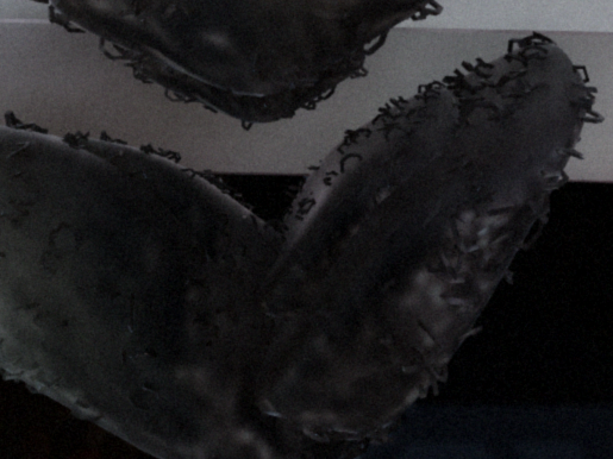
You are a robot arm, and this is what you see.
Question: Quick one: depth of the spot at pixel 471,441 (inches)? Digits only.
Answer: 24

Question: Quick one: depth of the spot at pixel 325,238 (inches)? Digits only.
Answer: 6

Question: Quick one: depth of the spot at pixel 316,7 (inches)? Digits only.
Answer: 6

